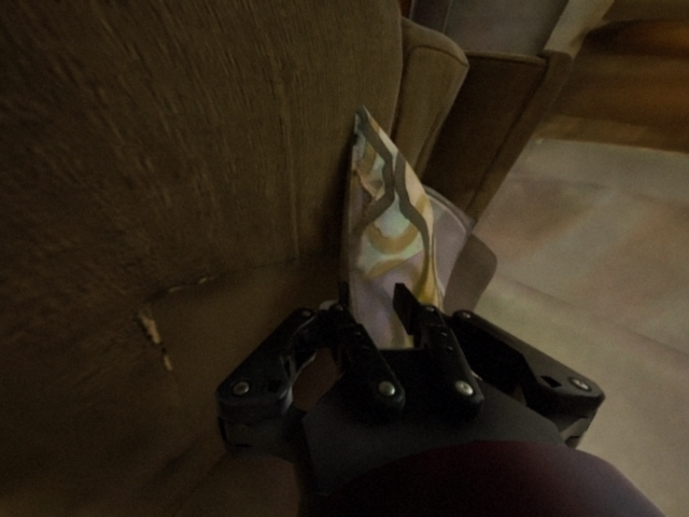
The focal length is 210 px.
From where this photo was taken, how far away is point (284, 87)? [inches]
5.9 in
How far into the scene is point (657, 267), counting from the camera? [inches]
39.5 in
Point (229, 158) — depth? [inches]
5.4 in
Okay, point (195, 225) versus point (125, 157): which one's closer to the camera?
Point (125, 157)
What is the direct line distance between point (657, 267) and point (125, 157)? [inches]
72.7 in
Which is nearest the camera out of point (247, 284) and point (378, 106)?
Point (247, 284)
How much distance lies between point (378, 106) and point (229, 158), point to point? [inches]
8.4 in
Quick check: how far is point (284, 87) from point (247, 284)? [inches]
6.7 in
